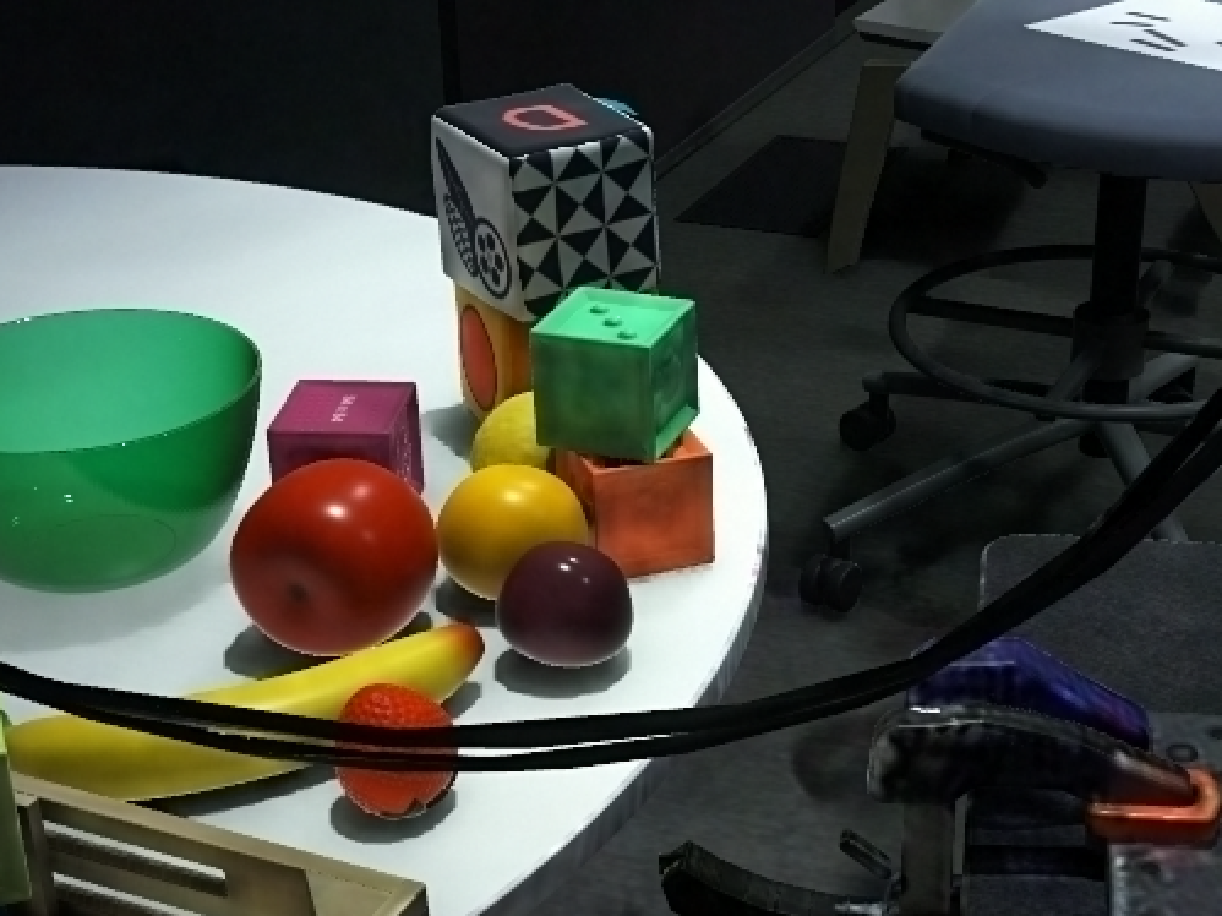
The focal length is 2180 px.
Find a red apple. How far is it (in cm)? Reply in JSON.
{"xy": [353, 579], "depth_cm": 83.3}
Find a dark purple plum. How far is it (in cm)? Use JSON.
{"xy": [579, 625], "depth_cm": 83.9}
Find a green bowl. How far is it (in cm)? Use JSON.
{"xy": [57, 503], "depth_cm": 85.2}
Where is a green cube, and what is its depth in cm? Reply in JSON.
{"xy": [615, 363], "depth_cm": 89.9}
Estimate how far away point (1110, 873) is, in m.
0.65
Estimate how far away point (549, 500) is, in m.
0.89
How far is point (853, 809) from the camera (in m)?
2.06
